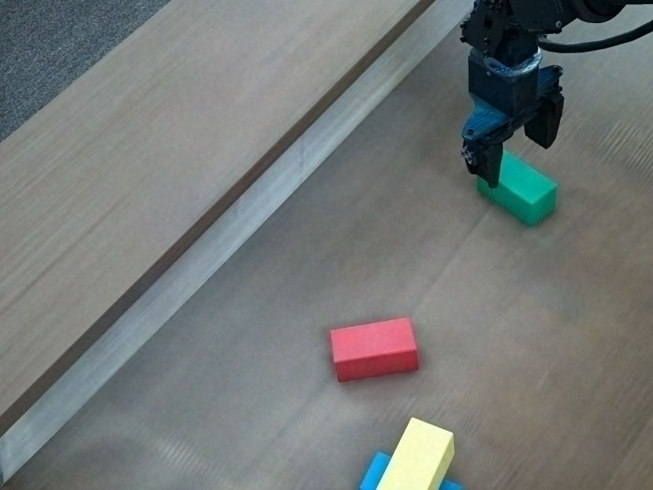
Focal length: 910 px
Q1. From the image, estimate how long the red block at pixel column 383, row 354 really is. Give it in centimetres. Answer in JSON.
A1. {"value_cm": 6.1}

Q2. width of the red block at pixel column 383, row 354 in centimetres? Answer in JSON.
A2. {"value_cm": 4.0}

